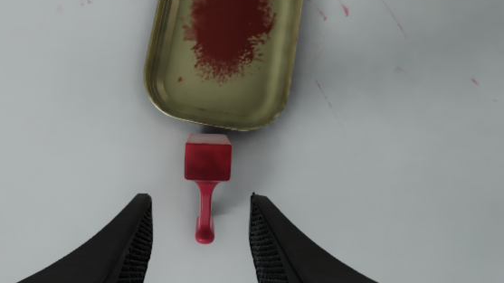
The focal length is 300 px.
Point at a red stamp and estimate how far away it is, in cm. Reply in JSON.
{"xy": [204, 153], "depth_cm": 13.4}
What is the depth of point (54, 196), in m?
0.172
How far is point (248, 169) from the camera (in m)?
0.176
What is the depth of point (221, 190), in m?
0.174
